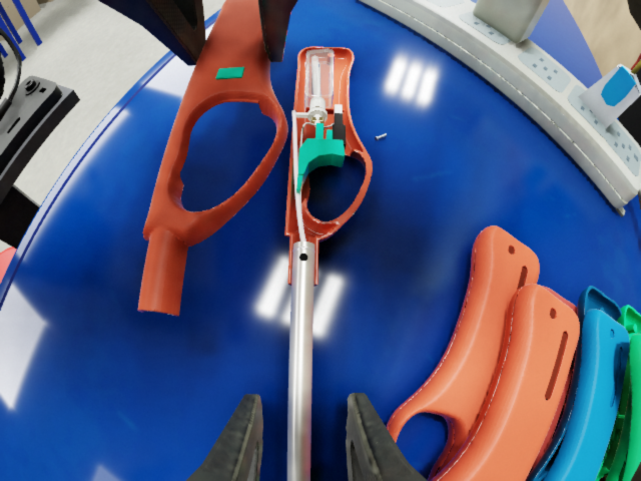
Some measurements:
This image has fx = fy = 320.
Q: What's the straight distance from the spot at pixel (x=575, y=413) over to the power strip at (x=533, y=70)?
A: Estimated: 21.2 cm.
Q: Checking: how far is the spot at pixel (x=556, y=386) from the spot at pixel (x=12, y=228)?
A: Straight line: 35.6 cm.
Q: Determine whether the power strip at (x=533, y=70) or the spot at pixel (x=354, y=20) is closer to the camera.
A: Should be the power strip at (x=533, y=70).
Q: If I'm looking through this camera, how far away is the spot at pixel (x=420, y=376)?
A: Depth: 11.9 cm.
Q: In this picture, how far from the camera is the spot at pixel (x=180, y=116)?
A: Roughly 8.7 cm.
